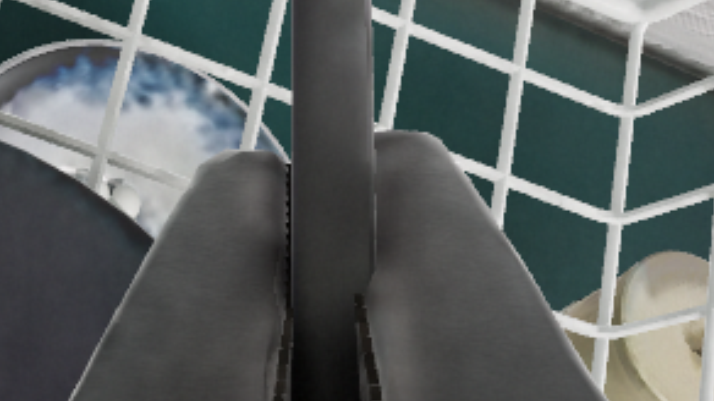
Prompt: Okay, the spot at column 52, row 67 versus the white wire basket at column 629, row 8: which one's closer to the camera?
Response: The white wire basket at column 629, row 8 is closer to the camera.

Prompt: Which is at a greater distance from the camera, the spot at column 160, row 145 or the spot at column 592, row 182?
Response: That would be the spot at column 592, row 182.

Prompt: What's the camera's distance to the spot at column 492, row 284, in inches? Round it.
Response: Roughly 3 inches.

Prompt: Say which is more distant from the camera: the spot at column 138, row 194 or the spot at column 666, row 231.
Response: Looks like the spot at column 666, row 231.

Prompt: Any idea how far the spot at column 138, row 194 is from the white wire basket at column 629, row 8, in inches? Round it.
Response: I get 13 inches.

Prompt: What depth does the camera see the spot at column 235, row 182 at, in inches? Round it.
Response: 3 inches from the camera.

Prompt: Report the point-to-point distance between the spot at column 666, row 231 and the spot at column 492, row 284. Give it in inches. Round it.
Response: Around 24 inches, point to point.

